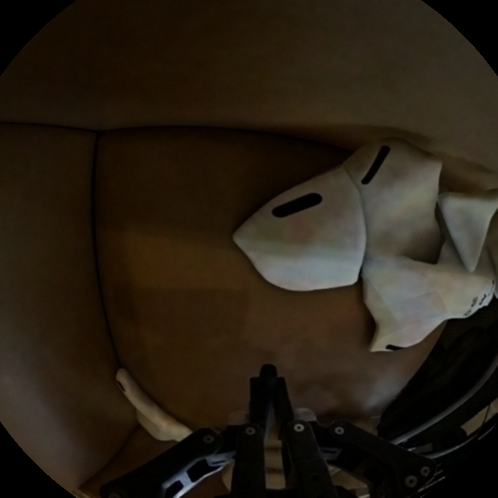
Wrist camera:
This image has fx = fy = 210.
Question: Am I closer to the black backpack at pixel (408, 409) or to the white cloth at pixel (155, 415)?
Answer: The white cloth.

